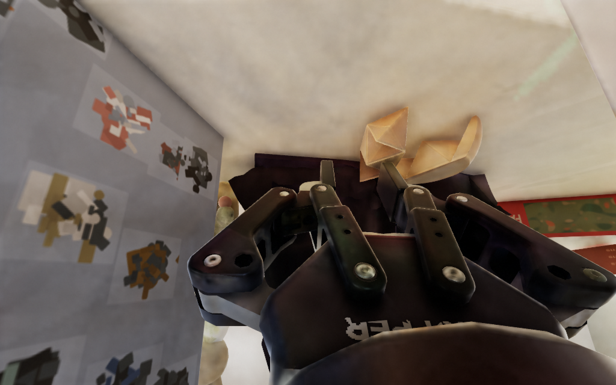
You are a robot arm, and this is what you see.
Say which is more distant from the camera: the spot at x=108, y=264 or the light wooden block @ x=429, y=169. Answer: The light wooden block @ x=429, y=169.
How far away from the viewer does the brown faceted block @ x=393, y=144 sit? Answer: About 144 mm.
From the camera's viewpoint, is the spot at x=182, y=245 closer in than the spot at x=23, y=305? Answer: No.
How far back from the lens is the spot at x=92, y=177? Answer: About 87 mm.
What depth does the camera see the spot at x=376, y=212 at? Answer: About 228 mm.
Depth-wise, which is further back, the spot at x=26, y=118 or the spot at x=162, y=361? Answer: The spot at x=162, y=361.
